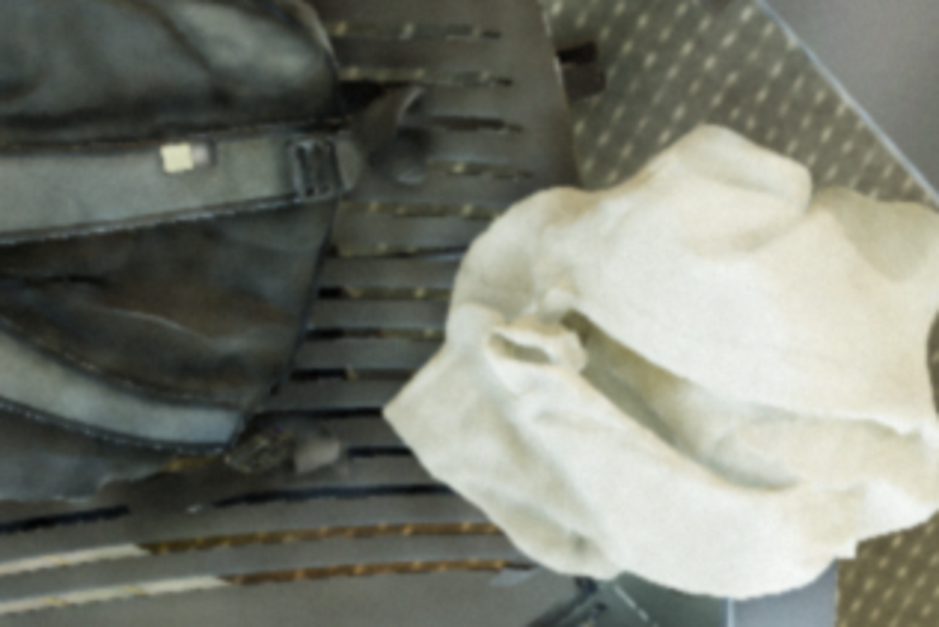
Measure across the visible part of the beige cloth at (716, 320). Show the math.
Real span ≈ 20.1 cm
Endpoints: (617, 576), (781, 156)
Span in pixels = √((781 - 617)² + (576 - 156)²) = 451 px
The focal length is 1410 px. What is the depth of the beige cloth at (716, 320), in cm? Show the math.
Depth = focal length × real span / span in pixels = 1410 × 20.1 / 451 = 62.8 cm
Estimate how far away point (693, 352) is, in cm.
59.5
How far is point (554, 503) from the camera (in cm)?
69.5
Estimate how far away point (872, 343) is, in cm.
60.9
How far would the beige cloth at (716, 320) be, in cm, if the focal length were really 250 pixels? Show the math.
Depth = focal length × real span / span in pixels = 250 × 20.1 / 451 = 11.1 cm
